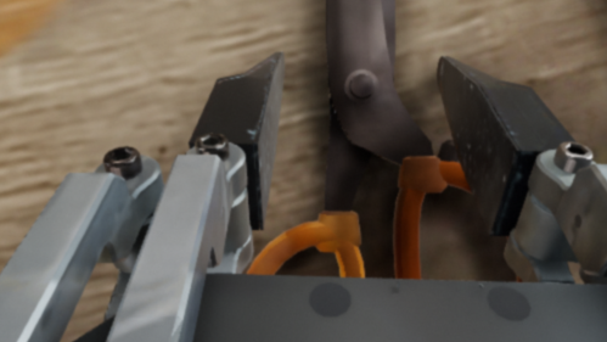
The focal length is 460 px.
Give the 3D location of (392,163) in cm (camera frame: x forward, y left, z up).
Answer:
(13.4, -2.6, 0.2)

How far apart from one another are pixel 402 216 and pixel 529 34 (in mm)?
67

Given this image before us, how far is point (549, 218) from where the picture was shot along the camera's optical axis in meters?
0.073

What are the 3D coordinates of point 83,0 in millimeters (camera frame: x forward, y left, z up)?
(137, 64, 50)

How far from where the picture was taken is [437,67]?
0.134 metres

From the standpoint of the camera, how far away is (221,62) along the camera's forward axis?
0.136 metres

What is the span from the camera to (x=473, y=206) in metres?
0.133

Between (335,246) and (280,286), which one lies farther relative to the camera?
(335,246)

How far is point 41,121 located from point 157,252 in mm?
110

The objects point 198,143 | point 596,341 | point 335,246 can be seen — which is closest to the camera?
point 596,341

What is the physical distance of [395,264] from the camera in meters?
0.127

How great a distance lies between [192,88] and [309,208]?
0.161 ft

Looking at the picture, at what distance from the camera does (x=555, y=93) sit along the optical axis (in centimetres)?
13.3

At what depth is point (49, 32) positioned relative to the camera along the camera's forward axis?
13.8 cm

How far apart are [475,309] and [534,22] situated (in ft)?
0.373

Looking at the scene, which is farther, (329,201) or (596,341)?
(329,201)

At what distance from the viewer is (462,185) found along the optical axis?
124mm
